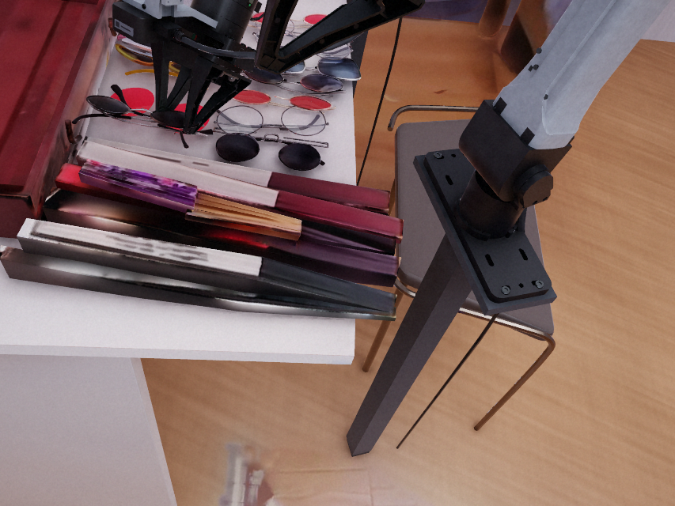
how far between the clear round glasses at (227, 119) and the black fan at (178, 292)
Give it in cm. Use a full sentence.
The Euclidean distance from the clear round glasses at (227, 119) to the black fan at (178, 292) measures 24 cm.
Okay, the purple floral fan at (289, 228) versus the clear round glasses at (227, 119): which one's closer to the camera? Use a full sentence.
Comparing how far the purple floral fan at (289, 228) and the clear round glasses at (227, 119) are from the camera, the nearer is the purple floral fan.
How far does the black round sunglasses at (110, 104) lie from the point of view of this shot (cm)? Use a full sentence.
The photo places the black round sunglasses at (110, 104) at a depth of 62 cm.
what is distance of the folded fan at (213, 267) to the camera
Give it in cm. Use a full sentence.
Relative to the camera, the folded fan at (213, 267) sits at a depth of 55 cm.
Estimate how far from the lens the black fan at (178, 292) is. Give it in cm. Use a full sentence.
The photo places the black fan at (178, 292) at a depth of 55 cm.
Is the spot at pixel (17, 459) less than 100 cm from the camera? Yes or no?
yes
